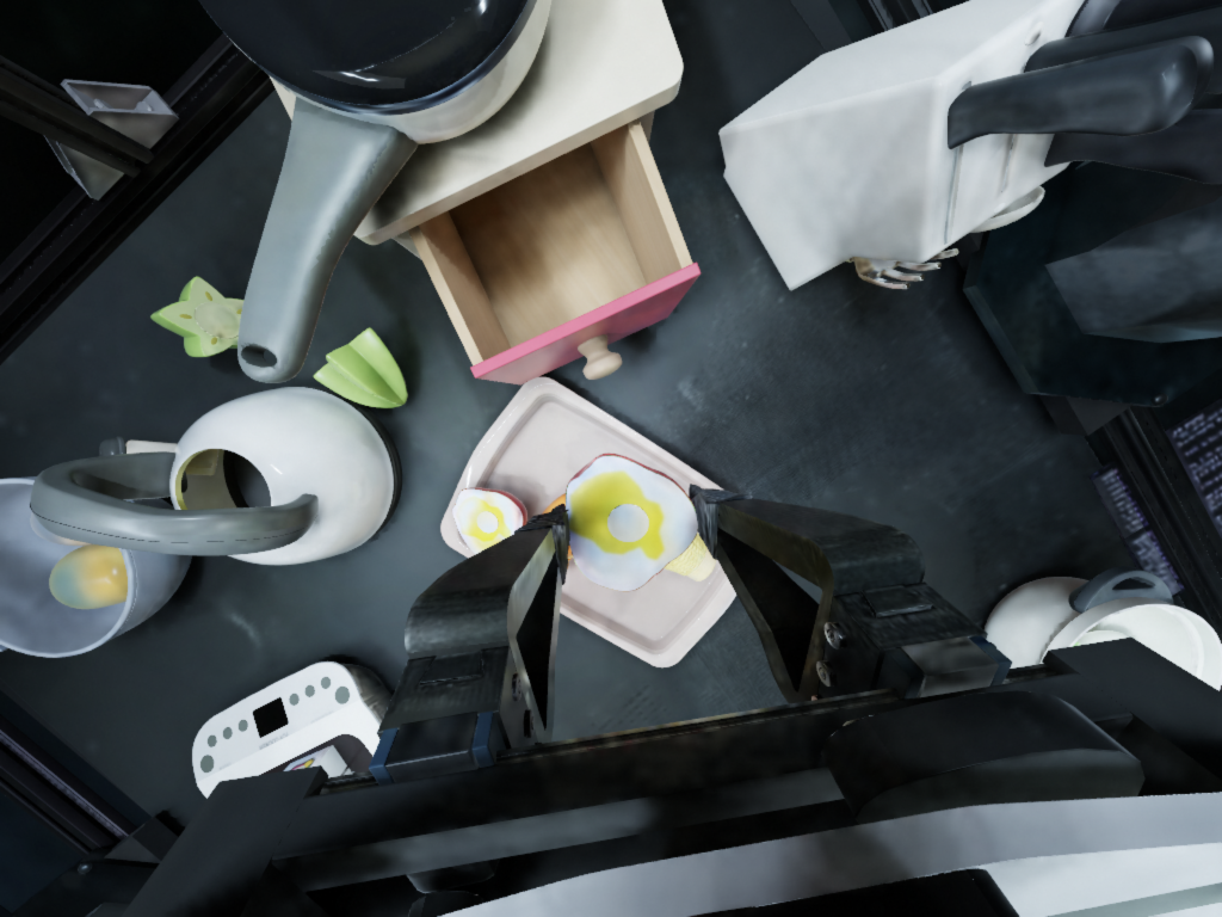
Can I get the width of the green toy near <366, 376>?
about 4.2 cm
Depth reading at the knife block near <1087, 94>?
about 9.7 cm
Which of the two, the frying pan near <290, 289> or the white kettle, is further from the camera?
the white kettle
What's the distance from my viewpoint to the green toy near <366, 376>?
about 23.2 cm
